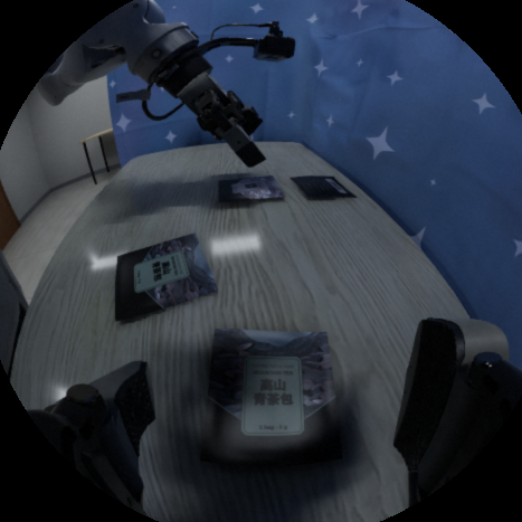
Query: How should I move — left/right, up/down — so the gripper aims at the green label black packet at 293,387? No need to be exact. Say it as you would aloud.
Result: one centimetre to the right and two centimetres down
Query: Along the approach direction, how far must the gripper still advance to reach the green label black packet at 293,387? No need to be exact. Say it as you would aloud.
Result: three centimetres
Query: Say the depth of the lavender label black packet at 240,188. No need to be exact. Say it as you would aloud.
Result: twenty-seven centimetres
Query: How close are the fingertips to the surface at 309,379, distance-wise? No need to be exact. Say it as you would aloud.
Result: four centimetres
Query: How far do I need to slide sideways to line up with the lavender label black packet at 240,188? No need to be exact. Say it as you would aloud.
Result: five centimetres to the left
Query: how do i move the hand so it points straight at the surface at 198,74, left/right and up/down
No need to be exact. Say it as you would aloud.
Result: eight centimetres to the left and twenty-four centimetres up
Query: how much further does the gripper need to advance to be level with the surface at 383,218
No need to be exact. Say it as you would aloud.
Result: seventeen centimetres
